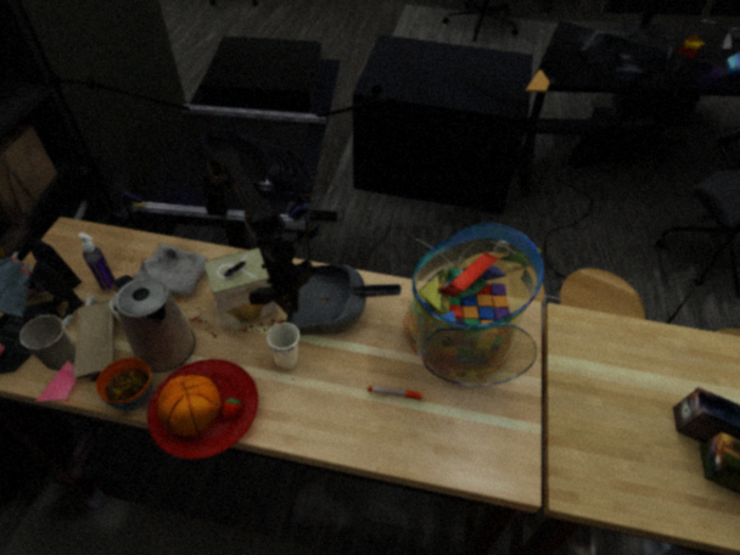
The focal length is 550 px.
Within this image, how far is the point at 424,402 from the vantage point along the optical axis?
4.553 ft

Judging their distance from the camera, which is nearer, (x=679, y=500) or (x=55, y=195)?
(x=679, y=500)

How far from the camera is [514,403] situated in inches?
54.85

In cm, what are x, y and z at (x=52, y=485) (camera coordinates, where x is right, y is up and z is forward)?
(-125.0, -81.8, 220.5)

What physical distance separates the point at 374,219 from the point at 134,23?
4.965ft

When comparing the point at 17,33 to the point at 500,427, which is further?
the point at 17,33

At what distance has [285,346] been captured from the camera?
145.2 cm

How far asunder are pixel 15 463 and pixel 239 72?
70.62 inches

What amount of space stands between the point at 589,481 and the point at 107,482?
184.1 centimetres

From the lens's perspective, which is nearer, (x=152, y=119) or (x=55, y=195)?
(x=55, y=195)

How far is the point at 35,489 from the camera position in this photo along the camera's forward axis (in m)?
2.192

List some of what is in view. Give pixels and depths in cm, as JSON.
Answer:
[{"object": "silver electric kettle", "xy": [141, 325], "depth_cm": 128.7}, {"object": "bowl", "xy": [119, 377], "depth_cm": 136.3}, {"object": "light brown flat box", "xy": [93, 335], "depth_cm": 145.3}]

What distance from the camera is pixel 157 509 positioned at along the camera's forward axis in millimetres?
2152

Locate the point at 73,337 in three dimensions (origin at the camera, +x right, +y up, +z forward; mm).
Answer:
(-787, -160, 1479)

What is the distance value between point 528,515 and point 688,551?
595 mm

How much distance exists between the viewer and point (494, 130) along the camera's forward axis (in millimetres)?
2814

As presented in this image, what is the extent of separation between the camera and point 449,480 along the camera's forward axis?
49.73 inches

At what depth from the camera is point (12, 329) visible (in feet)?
4.771
